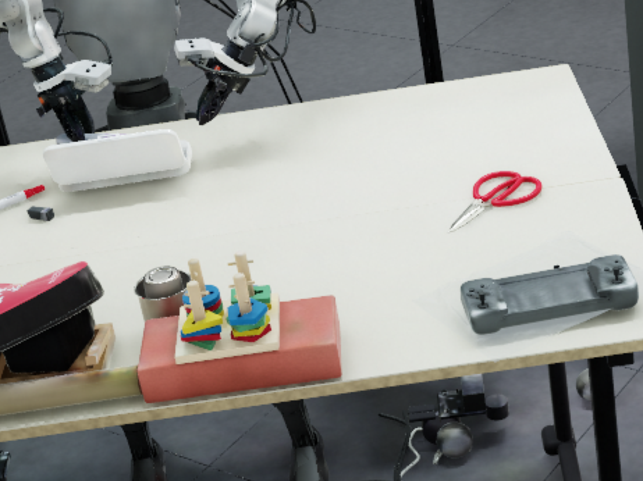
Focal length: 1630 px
### What is the depth value of the point at (x=247, y=214)?
It's 7.8 ft away.

### What's the camera depth reading for the long beige cylinder at (x=32, y=391)?
The depth is 6.5 ft.

### Give me the depth of the red box at (x=298, y=355).
Looks like 6.4 ft.

